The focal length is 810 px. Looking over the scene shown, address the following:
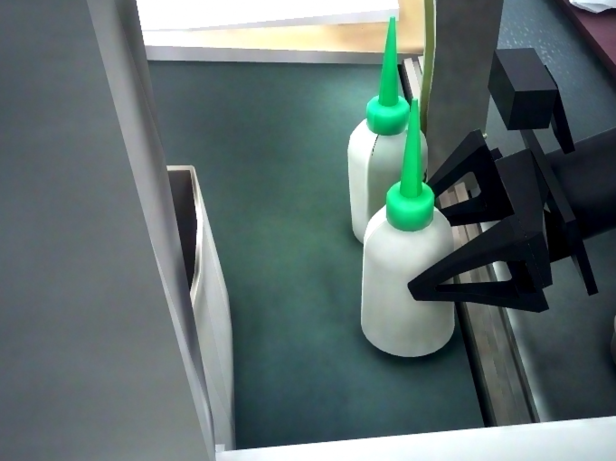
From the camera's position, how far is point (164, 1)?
88.4 centimetres

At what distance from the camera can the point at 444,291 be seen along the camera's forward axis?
0.485 metres

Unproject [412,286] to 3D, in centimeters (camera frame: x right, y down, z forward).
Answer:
(6.2, 3.4, 48.4)

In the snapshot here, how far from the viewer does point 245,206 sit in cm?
66.0

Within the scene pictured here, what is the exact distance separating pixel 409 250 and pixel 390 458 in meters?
0.189

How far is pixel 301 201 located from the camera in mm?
662

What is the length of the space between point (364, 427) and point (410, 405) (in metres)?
0.033

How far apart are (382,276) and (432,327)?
0.176 ft

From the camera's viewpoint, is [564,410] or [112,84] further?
[564,410]

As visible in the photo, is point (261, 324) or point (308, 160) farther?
point (308, 160)

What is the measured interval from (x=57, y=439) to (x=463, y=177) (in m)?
0.455

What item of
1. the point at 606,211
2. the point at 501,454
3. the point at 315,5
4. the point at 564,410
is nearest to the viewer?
the point at 501,454

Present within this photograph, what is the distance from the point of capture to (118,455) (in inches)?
10.78

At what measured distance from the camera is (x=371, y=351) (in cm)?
54.6

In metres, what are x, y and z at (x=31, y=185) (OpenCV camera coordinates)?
(-0.066, -0.011, 0.195)

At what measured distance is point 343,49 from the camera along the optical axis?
2.662ft

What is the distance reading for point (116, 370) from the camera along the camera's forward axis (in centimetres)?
24.4
